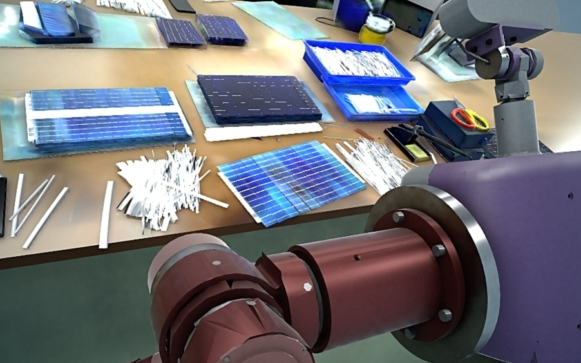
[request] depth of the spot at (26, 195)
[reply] 82.7 cm
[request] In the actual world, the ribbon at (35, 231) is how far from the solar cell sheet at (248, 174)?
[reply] 44.8 cm
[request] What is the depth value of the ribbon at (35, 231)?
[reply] 77.1 cm
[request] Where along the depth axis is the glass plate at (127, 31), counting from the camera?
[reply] 139.6 cm
